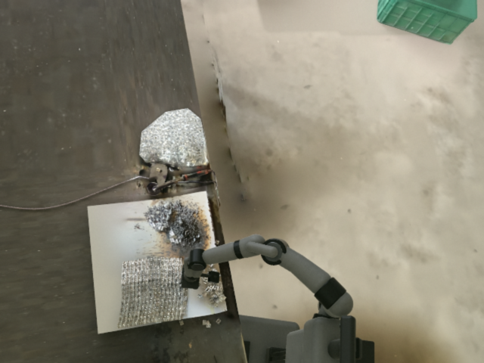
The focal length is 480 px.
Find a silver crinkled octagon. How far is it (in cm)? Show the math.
Position in the image: (184, 130)
Edges: (140, 145), (204, 135)
Size in the image = sqrt((204 - 140)**2 + (145 - 135)**2) = 65 px
Physical size ~ 29.3 cm
Distance = focal length * physical size / size in the image = 480 * 29.3 / 65 = 216.4 cm
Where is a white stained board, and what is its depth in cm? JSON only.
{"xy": [174, 237], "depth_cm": 198.7}
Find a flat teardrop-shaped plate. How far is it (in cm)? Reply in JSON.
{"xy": [161, 178], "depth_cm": 209.8}
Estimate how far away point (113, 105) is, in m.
2.187
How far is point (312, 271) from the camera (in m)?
1.533
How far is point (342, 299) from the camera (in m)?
1.490
